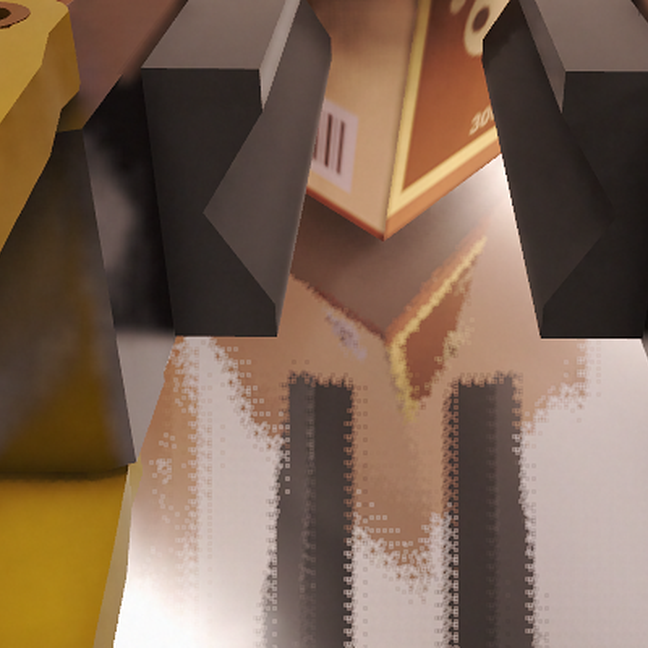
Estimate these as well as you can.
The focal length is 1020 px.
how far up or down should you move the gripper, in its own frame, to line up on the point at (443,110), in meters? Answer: 0.019 m down
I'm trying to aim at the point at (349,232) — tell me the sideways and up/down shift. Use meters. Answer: 0.009 m to the left / 0.044 m down
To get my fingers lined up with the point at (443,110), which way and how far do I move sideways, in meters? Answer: 0.005 m to the right
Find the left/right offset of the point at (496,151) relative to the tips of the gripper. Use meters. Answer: 0.015 m to the right
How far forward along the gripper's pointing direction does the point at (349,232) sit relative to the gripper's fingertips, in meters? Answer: ~0.020 m
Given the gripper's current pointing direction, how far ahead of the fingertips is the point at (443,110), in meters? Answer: ~0.007 m
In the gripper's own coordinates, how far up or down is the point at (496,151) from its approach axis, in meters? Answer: 0.032 m down
